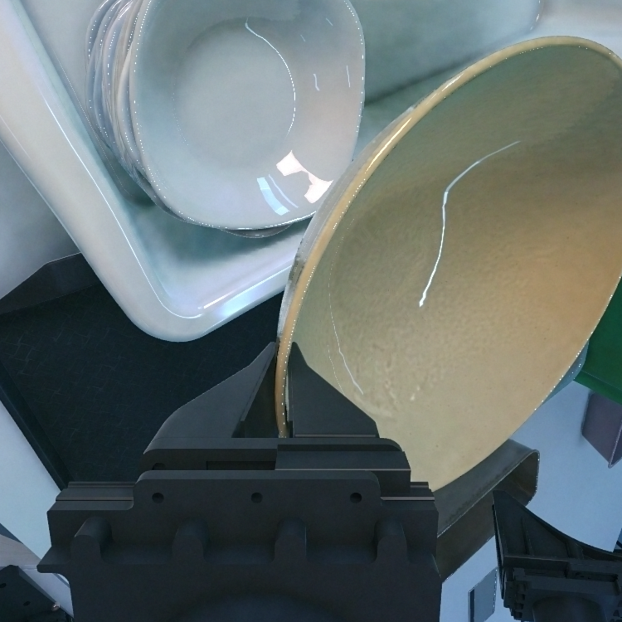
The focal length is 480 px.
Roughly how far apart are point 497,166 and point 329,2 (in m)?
0.12

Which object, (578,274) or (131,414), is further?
(131,414)

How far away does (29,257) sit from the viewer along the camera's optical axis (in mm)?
338

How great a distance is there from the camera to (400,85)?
1.409 feet

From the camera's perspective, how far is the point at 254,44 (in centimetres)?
25.0

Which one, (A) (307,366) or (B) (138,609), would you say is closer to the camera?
(B) (138,609)

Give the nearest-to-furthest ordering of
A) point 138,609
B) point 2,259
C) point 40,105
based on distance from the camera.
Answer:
point 138,609 < point 40,105 < point 2,259

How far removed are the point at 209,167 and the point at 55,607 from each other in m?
0.48

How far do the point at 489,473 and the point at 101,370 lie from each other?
63.0cm

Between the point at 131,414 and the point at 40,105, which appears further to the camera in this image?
the point at 131,414

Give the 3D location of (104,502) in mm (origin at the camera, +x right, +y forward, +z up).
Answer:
(-43, 99, -40)

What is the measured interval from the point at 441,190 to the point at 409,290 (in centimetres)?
6.2

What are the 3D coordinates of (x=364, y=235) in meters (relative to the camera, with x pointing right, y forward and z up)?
(0.028, 0.249, 0.040)

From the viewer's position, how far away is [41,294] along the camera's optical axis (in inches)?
12.65

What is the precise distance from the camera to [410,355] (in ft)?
0.97

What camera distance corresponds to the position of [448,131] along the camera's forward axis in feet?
0.71

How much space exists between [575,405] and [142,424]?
0.94 m

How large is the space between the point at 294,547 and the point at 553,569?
1.418 feet

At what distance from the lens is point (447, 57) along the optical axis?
44.3cm

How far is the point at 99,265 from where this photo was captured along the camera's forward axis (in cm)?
22.1

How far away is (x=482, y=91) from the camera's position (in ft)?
0.61

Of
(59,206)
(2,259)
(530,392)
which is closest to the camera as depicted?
(59,206)

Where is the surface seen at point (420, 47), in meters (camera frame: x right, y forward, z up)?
(0.098, 0.423, 0.235)
